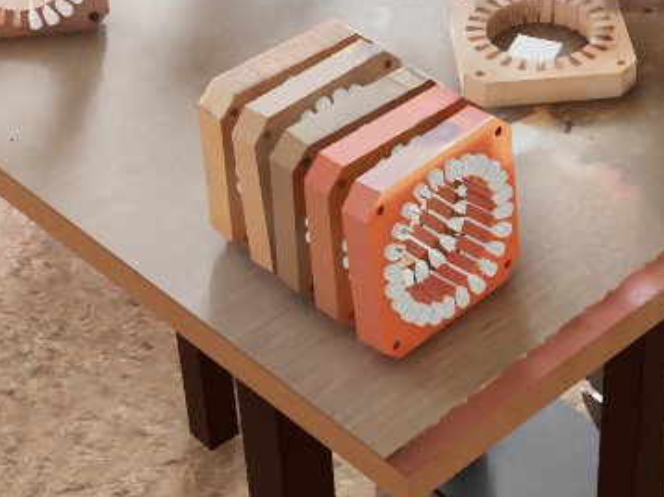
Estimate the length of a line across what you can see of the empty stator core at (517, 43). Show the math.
Actual span: about 13.1 cm
Endpoints: (454, 48), (628, 35)
Span in the image = sqrt((628 - 454)^2 + (48 - 35)^2) = 174 px
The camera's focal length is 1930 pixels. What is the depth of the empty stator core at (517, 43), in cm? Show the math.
Depth = focal length * actual span / span in the image = 1930 * 13.1 / 174 = 145.3 cm
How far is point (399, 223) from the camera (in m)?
1.162
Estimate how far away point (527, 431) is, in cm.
232.9
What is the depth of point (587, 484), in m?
2.260
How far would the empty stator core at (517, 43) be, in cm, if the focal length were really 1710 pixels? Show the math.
Depth = focal length * actual span / span in the image = 1710 * 13.1 / 174 = 128.7 cm
